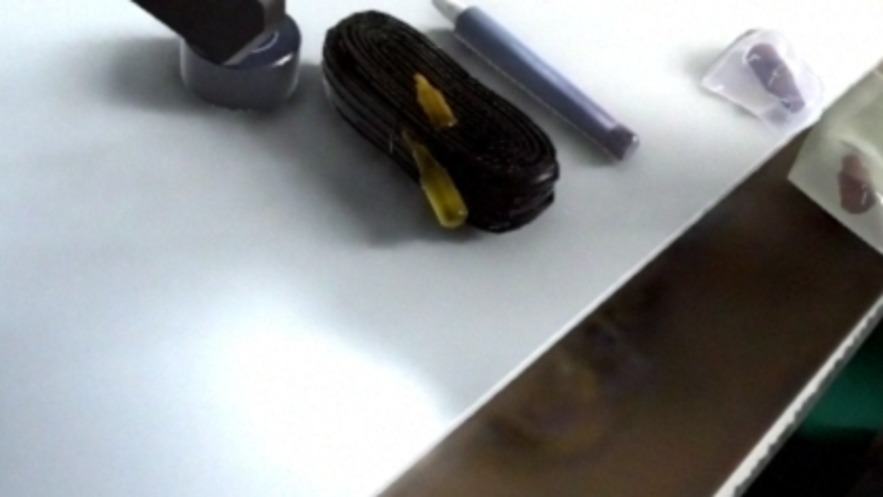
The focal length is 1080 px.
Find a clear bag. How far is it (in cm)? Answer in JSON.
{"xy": [881, 166], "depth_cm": 48.1}
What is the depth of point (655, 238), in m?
0.44
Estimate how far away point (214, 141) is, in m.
0.43
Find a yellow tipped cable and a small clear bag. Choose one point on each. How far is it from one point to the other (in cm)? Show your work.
Yellow tipped cable: at (439, 126), depth ≈ 41.1 cm
Small clear bag: at (779, 97), depth ≈ 50.0 cm
Gap in the image plane ≈ 16.0 cm
Depth gap = 50.0 - 41.1 = 8.9 cm
Straight-line distance = √(gap in the image plane² + depth gap²) = √(16.0² + 8.9²) = 18.3 cm
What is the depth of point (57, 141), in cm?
41.5
